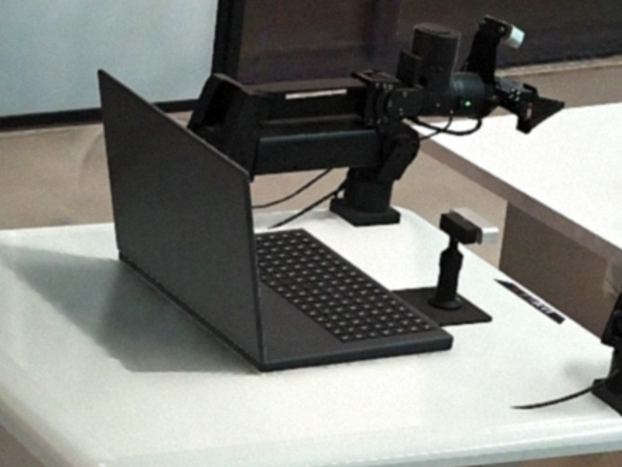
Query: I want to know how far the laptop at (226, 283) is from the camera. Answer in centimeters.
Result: 395 cm
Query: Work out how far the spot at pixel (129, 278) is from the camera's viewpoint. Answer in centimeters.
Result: 417 cm
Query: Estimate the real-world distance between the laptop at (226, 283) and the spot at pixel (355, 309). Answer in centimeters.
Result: 22 cm
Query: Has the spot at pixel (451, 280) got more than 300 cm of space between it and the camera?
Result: Yep
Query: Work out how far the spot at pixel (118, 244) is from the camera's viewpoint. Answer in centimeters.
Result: 420 cm
